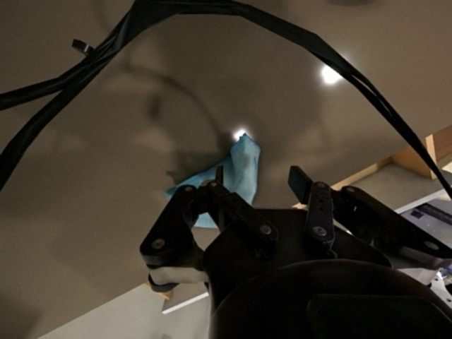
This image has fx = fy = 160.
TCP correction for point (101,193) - left 25 centimeters, down 8 centimeters
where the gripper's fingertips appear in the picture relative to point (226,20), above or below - below
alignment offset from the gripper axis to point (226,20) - left 3 centimeters, up 15 centimeters
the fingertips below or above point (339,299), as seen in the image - above
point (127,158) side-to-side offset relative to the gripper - left 19 centimeters
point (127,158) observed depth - 25 centimeters
